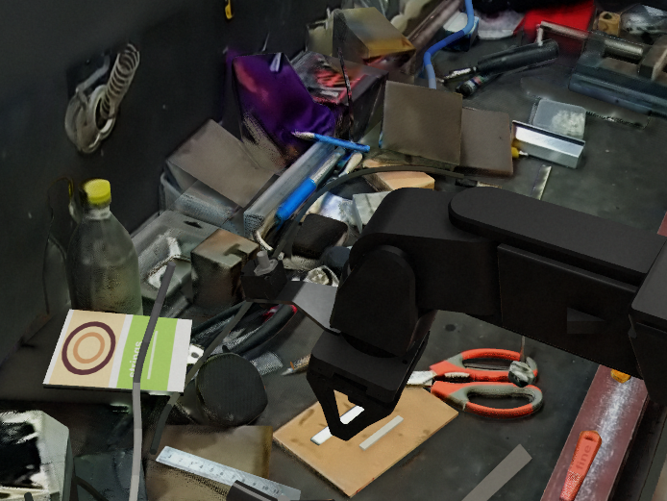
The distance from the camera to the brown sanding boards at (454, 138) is 1.4 meters.
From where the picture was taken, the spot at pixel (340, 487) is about 1.0 meters away.
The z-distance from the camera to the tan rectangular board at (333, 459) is 1.1 meters.
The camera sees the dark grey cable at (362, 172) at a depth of 1.4 meters.
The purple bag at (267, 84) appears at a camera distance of 1.4 meters.
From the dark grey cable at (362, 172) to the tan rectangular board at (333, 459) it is 0.4 meters.
